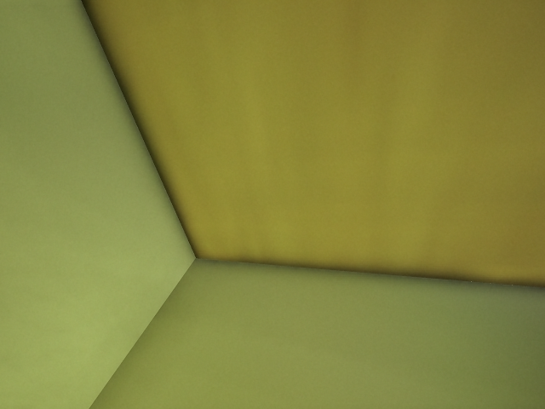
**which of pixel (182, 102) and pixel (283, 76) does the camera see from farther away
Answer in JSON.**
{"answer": "pixel (182, 102)"}

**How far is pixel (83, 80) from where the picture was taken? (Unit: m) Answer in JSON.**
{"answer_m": 0.139}

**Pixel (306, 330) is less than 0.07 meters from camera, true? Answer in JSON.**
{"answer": false}

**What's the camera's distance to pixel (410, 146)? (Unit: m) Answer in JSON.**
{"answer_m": 0.145}

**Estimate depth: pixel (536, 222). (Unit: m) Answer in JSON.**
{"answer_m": 0.154}

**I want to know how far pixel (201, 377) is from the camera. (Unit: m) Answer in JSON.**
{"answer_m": 0.147}

